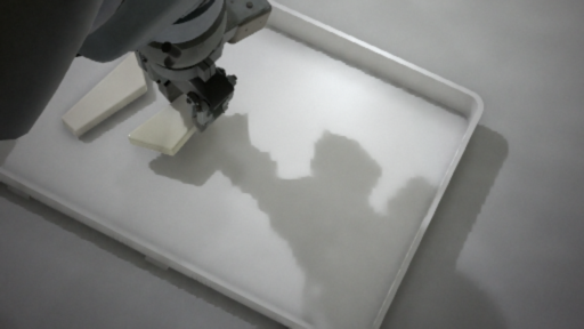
depth check: pixel x=245, y=23 vs pixel x=319, y=66, which is farther
Options: pixel x=245, y=23 | pixel x=319, y=66
pixel x=319, y=66
Need depth of pixel x=131, y=138 from the camera.
Options: 96.2 cm | 255.5 cm | 59.0 cm | 156.8 cm
96.2 cm
Please tell me whether pixel x=280, y=163 or pixel x=98, y=42 is farther from the camera.
Options: pixel x=280, y=163 | pixel x=98, y=42
pixel x=280, y=163
How far is pixel x=327, y=306 from pixel x=129, y=62?
Options: 96.1 cm | 53.0 cm | 29.2 cm
29.2 cm
How far apart are pixel x=280, y=163 and pixel x=98, y=42 in real space, point to point?
Options: 24.1 cm | 51.4 cm | 11.3 cm | 109.3 cm
51.4 cm
